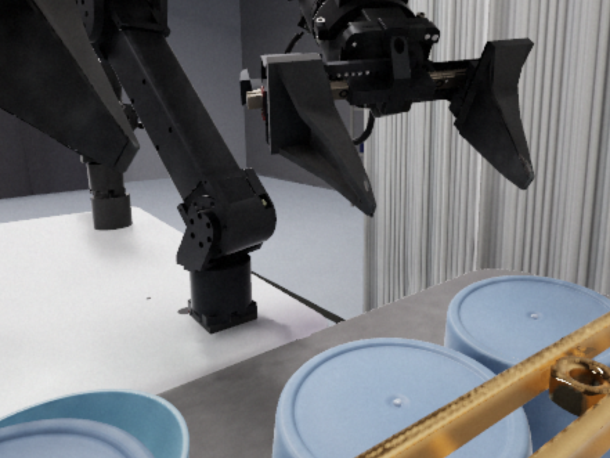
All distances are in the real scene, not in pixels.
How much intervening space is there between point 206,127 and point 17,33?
1.087 feet

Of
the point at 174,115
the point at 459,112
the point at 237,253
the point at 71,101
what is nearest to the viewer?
the point at 71,101

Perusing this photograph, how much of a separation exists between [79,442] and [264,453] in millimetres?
225

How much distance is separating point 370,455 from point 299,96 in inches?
7.07

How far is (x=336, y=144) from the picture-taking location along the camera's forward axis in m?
0.201

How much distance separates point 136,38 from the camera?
0.443m

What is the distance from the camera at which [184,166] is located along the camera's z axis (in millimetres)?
423

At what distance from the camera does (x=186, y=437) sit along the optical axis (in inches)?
8.98

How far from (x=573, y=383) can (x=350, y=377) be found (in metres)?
0.060

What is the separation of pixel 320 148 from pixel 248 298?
260mm

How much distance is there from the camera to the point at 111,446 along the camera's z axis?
0.314 ft

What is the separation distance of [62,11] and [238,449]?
272 millimetres

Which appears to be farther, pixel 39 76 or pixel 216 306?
pixel 216 306

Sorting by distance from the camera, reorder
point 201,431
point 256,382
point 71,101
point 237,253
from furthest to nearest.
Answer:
point 237,253, point 256,382, point 201,431, point 71,101

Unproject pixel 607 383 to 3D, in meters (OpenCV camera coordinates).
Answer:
(0.045, 0.023, 0.065)

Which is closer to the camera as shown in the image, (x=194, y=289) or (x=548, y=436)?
(x=548, y=436)

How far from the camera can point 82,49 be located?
0.119 meters

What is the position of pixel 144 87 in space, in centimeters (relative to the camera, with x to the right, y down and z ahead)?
(-16.0, -14.5, 43.5)

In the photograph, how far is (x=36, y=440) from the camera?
9.7 centimetres

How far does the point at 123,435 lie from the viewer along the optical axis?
0.097 metres

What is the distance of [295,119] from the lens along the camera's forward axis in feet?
0.765

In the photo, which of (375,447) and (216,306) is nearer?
(375,447)

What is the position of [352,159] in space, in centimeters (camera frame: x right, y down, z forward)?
(2.2, -3.3, 19.8)
